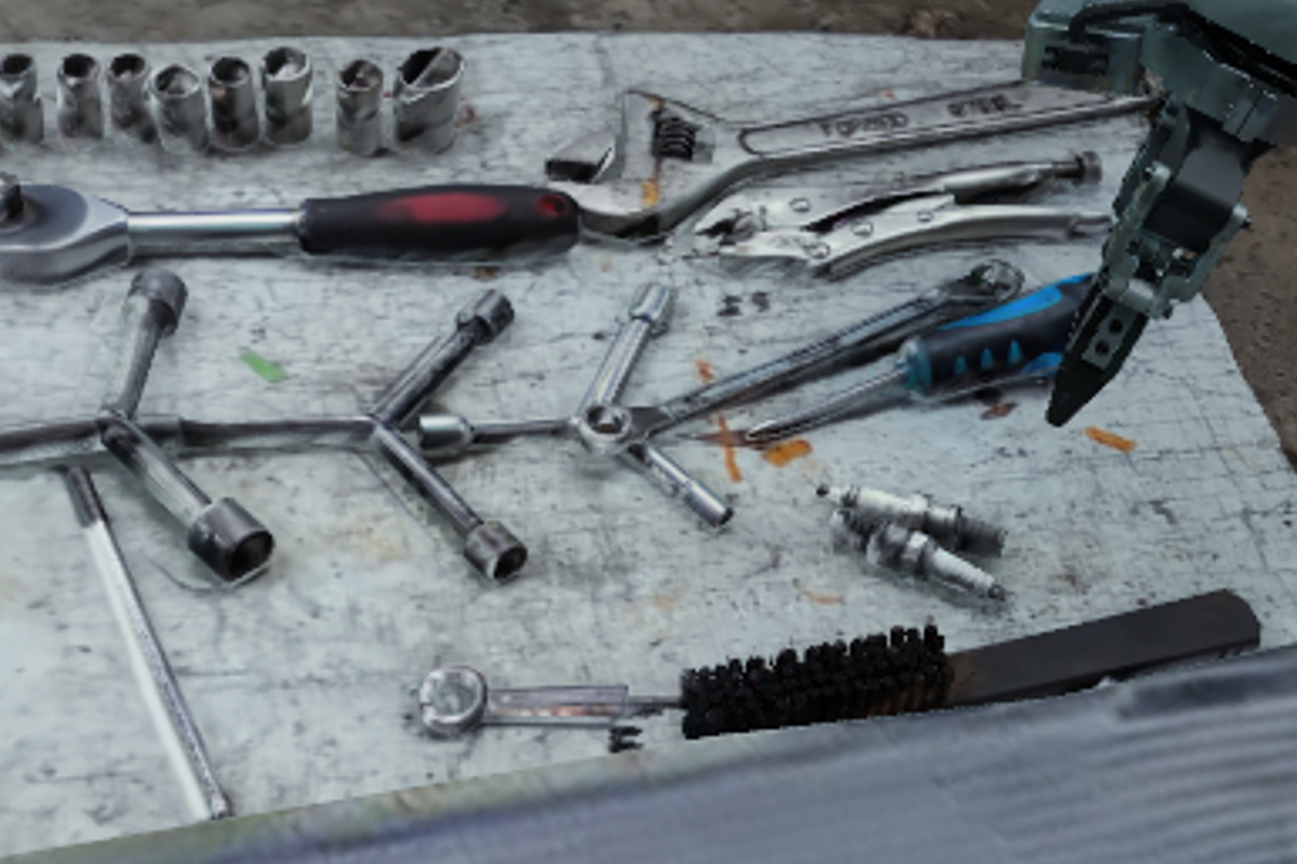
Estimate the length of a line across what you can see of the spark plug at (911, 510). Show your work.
Real span ~ 6.6 cm
Edges: (850, 484), (1000, 549)
Apparent span = sqrt((1000 - 850)**2 + (549 - 484)**2) = 163 px
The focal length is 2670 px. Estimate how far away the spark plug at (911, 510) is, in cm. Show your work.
Distance from the camera = focal length * real span / apparent span = 2670 * 6.6 / 163 = 108.1 cm
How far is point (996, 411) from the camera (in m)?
1.146
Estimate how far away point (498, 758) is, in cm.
101.8
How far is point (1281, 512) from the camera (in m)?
1.115
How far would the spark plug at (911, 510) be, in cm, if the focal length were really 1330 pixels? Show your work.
Distance from the camera = focal length * real span / apparent span = 1330 * 6.6 / 163 = 53.9 cm
